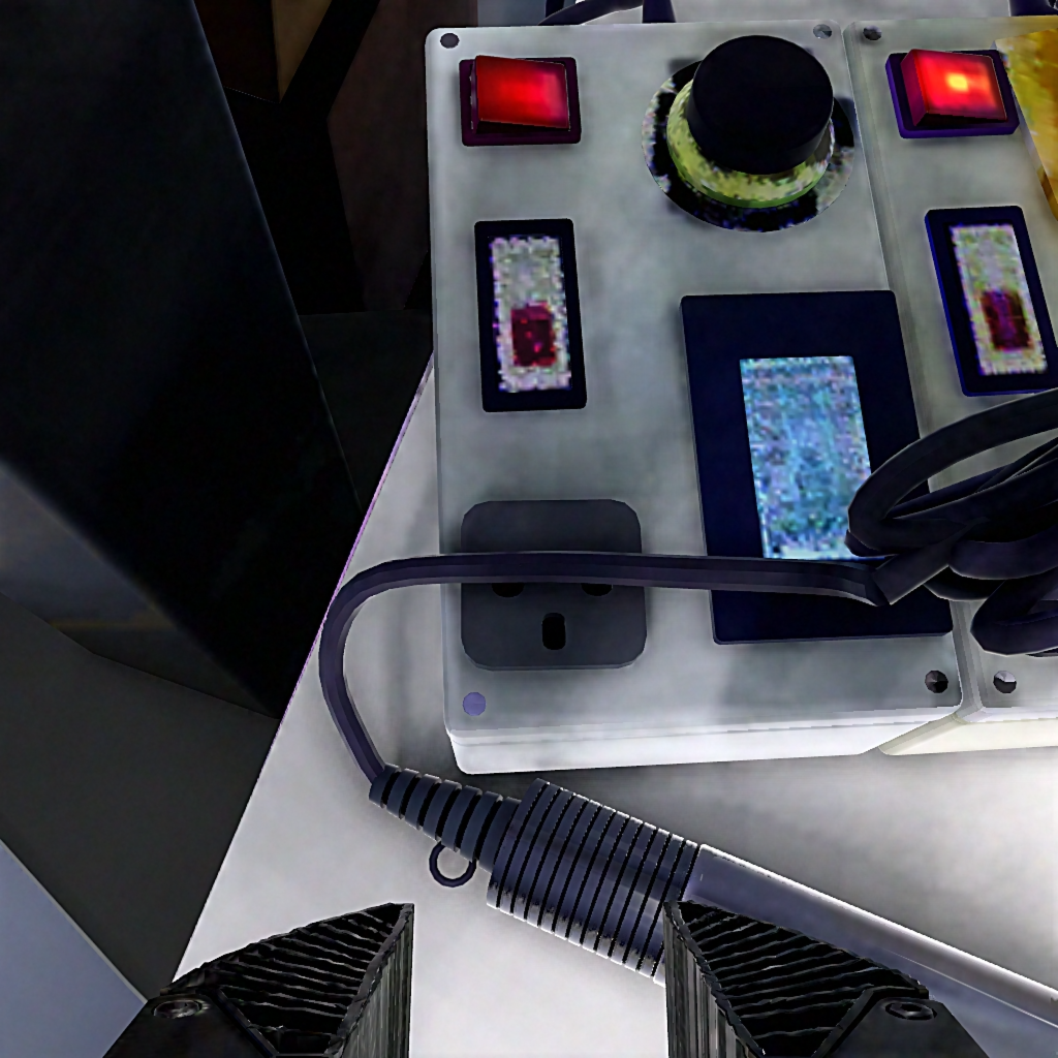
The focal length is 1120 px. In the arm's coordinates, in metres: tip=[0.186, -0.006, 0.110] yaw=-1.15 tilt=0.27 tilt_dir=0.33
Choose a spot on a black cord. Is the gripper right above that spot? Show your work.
Black cord: pixel (817, 571)
Going straight down, the gripper lands at: (522, 959)
Gap right in the picture ≈ 0.050 m
Gap up in the picture ≈ 0.068 m
Picture right, in the arm's axes = (cos(yaw), sin(yaw)) = (cos(-1.15), sin(-1.15)) = (0.408, -0.913)
Picture up, in the arm's axes = (-sin(yaw), cos(yaw)) = (0.913, 0.408)
Move = gap right × picture right + gap up × picture up = 0.050 × (0.408, -0.913) + 0.068 × (0.913, 0.408) = (0.082, -0.018) m
Target = tip + move = (0.186, -0.006) + (0.082, -0.018) = (0.268, -0.024) m
Distance to move = √(0.082² + (-0.018)²) = 0.084 m
Lined up (within 0.02 m)? 0.084 ≥ 0.02, so no
